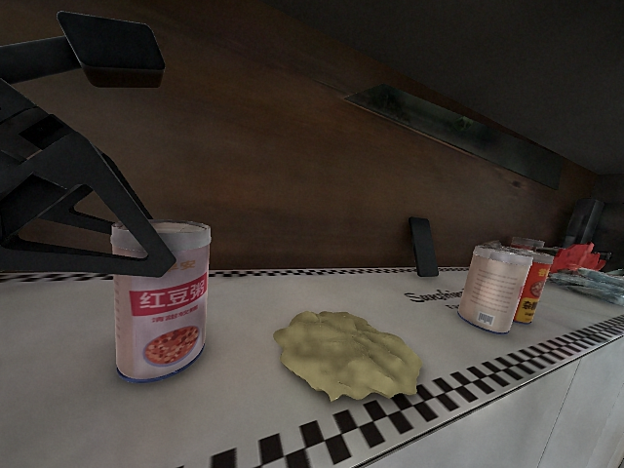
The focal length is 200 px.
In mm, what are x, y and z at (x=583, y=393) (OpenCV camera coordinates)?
(437, 256, 318)

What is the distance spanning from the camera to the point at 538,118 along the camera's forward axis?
0.556 metres

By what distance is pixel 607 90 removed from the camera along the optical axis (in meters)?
0.418

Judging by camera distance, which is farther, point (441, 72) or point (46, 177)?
point (441, 72)

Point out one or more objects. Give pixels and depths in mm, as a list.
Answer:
- snack bag (592,293): 524 mm
- olive-yellow cloth (336,369): 177 mm
- pale pink can (144,338): 146 mm

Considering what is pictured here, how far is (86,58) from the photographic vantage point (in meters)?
0.108

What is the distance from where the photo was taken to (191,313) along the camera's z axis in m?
0.164

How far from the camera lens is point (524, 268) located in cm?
27.2

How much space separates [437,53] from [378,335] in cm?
51.8

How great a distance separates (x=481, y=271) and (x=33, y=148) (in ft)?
1.609

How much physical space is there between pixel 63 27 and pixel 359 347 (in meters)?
0.303

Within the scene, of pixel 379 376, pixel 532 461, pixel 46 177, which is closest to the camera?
pixel 46 177

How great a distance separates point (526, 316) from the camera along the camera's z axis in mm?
327

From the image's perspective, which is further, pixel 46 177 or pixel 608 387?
pixel 608 387

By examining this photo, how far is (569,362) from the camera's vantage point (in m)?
0.251

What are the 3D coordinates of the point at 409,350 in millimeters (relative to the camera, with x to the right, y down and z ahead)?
(102, 122, 207)

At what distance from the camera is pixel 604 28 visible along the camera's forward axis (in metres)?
0.297

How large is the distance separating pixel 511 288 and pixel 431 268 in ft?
0.825
